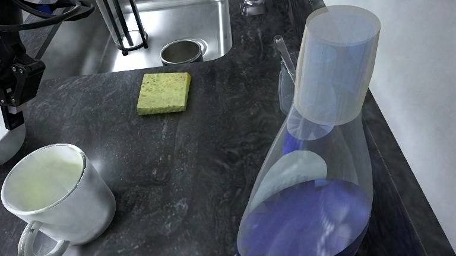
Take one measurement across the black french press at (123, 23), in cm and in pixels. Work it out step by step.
Actual size: about 8.9 cm
Opposite edges: (108, 29), (140, 17)
Apparent size = sqrt((140 - 108)^2 + (29 - 17)^2) = 34 px
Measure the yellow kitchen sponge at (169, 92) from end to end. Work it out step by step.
Actual size: about 7.6 cm
Opposite edges: (139, 94), (188, 91)
Apparent size = sqrt((188 - 139)^2 + (94 - 91)^2) = 49 px
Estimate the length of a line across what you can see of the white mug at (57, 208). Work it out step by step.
Actual size: about 11.1 cm
Opposite edges: (30, 153), (76, 245)
Apparent size = sqrt((76 - 30)^2 + (245 - 153)^2) = 103 px
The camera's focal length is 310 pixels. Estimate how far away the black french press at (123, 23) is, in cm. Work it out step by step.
Depth = focal length * actual size / apparent size = 310 * 8.9 / 34 = 81.1 cm
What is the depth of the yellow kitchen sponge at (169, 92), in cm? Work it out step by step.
Depth = focal length * actual size / apparent size = 310 * 7.6 / 49 = 48.1 cm
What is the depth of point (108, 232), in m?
0.35
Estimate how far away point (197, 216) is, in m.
0.35
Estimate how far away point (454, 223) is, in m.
0.20
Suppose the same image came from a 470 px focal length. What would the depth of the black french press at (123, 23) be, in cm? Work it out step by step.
Depth = focal length * actual size / apparent size = 470 * 8.9 / 34 = 123.0 cm
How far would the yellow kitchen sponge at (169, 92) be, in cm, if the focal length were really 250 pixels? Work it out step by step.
Depth = focal length * actual size / apparent size = 250 * 7.6 / 49 = 38.8 cm
